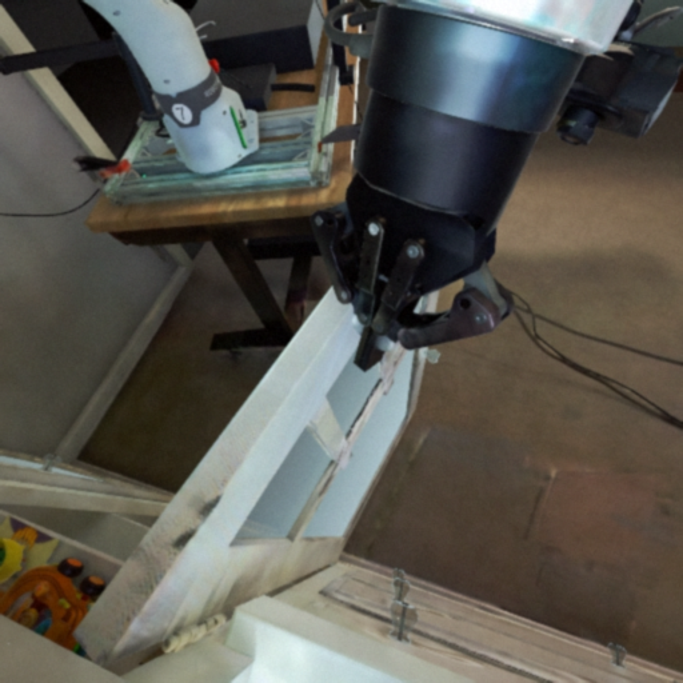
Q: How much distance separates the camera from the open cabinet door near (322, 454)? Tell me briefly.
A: That's 39.3cm.
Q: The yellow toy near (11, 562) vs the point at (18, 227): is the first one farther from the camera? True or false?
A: false
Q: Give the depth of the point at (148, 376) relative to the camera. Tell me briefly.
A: About 138.0cm from the camera.
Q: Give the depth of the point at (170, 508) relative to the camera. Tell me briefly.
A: The depth is 20.0cm.
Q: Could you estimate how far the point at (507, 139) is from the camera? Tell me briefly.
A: Approximately 11.9cm.
